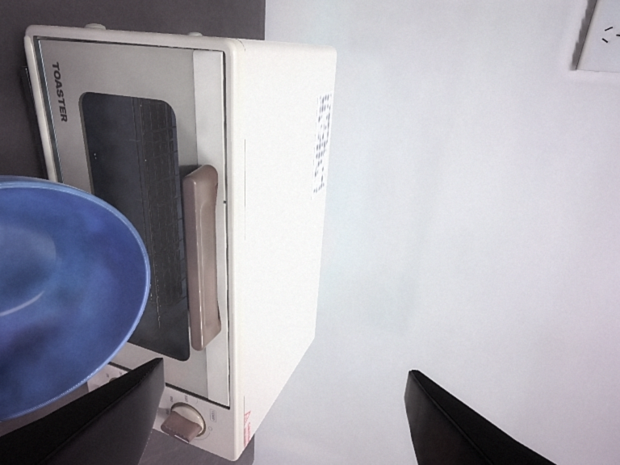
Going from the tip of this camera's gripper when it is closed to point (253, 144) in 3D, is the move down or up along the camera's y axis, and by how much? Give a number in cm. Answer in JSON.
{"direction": "up", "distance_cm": 10.4}

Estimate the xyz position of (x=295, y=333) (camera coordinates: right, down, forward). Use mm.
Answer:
(-16, 114, 487)

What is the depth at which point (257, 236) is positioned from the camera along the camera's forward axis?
0.34 m

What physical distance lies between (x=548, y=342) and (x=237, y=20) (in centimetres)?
69.9

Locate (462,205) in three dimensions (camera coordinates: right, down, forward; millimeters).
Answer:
(242, -43, 683)

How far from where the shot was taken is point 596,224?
62.4 centimetres

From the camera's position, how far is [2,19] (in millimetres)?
325

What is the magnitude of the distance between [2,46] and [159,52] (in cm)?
14.6

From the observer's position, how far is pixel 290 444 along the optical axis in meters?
1.01

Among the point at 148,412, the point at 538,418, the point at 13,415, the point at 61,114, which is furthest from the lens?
the point at 538,418

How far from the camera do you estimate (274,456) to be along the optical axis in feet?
3.42

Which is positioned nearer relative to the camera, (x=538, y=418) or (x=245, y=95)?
(x=245, y=95)

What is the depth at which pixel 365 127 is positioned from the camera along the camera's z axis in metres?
0.70

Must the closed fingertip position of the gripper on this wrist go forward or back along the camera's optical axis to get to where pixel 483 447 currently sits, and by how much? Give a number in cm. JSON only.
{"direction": "back", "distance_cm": 4.1}

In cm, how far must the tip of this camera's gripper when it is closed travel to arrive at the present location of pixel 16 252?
21.2

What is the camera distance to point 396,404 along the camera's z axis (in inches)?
33.86

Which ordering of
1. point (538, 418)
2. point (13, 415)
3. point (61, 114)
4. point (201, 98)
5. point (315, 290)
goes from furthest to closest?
point (538, 418)
point (315, 290)
point (61, 114)
point (201, 98)
point (13, 415)

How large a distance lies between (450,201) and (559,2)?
0.968 feet

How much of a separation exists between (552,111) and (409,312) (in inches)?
15.51

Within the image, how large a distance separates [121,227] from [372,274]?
1.928 feet

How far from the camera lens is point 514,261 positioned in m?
0.68

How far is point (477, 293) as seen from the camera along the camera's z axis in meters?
0.72

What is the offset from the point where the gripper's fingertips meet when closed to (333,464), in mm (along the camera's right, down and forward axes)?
(61, 484, 856)

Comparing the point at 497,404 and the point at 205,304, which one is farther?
the point at 497,404

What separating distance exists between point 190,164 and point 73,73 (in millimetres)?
112

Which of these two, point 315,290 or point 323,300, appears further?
point 323,300

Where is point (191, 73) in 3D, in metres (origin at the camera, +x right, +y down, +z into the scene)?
(-0.076, -0.102, 0.278)
